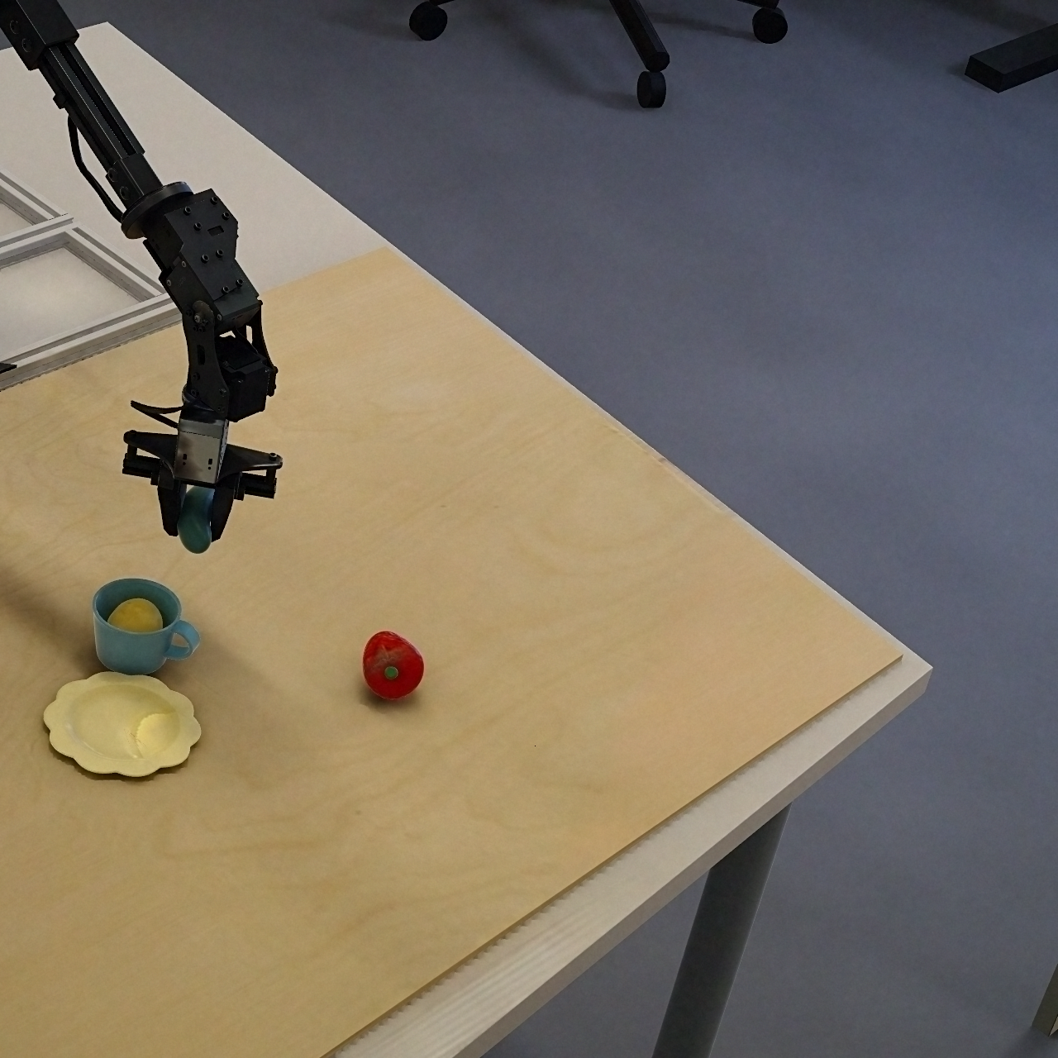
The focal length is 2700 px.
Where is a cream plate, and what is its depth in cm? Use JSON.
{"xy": [145, 715], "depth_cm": 171.9}
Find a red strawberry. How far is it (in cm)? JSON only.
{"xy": [395, 679], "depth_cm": 176.2}
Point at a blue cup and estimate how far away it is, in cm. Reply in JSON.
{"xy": [118, 650], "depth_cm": 173.3}
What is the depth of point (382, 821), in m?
1.684
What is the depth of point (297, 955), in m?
1.580
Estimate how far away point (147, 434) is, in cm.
172.6
